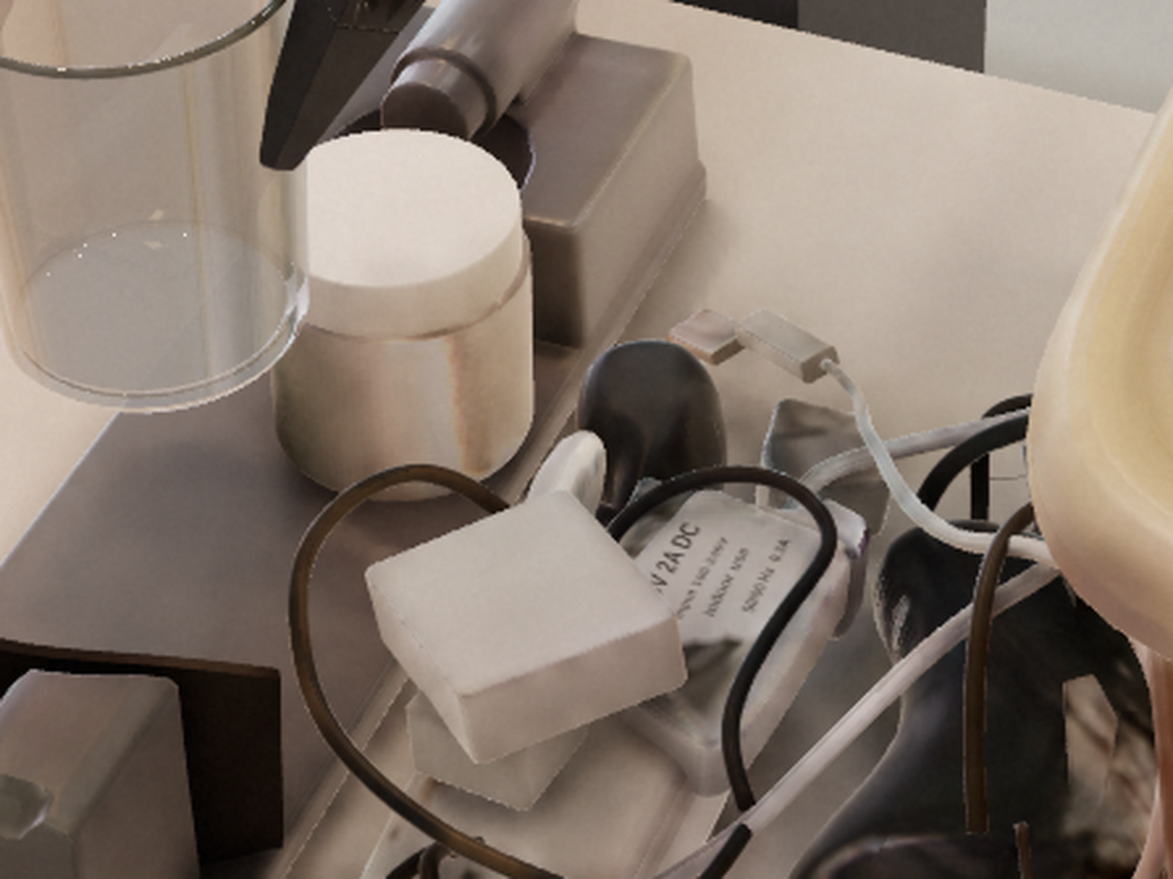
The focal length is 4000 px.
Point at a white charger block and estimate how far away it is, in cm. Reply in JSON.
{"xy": [591, 631], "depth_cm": 79.0}
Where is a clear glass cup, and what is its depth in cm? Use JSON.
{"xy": [192, 276], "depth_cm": 82.3}
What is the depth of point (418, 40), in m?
0.97
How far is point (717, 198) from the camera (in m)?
1.03
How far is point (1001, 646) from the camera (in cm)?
83.2
